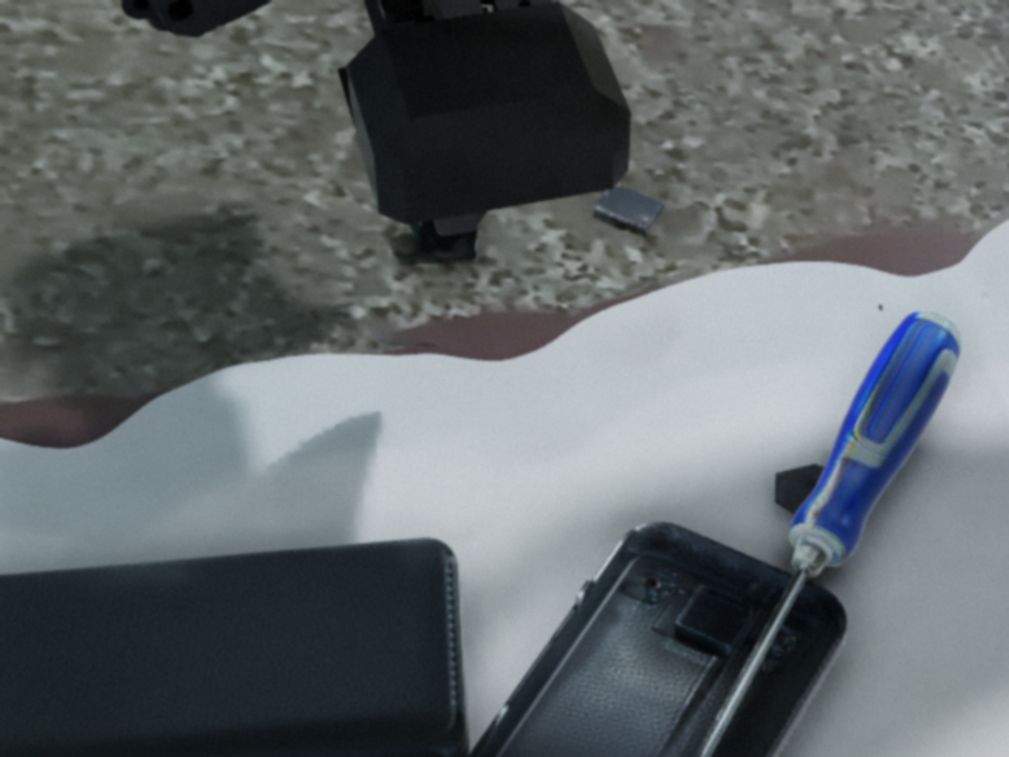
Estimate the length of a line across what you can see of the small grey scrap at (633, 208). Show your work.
True span ≈ 1.9 cm
Opposite edges: (603, 196), (656, 218)
Span in the image = sqrt((656 - 603)^2 + (218 - 196)^2) = 57 px
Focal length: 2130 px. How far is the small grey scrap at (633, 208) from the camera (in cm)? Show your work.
Distance = focal length * true span / span in the image = 2130 * 1.9 / 57 = 71.0 cm
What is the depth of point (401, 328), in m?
0.657
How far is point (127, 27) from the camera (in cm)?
75.4
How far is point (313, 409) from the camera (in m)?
0.637
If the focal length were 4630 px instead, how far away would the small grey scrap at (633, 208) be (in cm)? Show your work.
Distance = focal length * true span / span in the image = 4630 * 1.9 / 57 = 154.3 cm
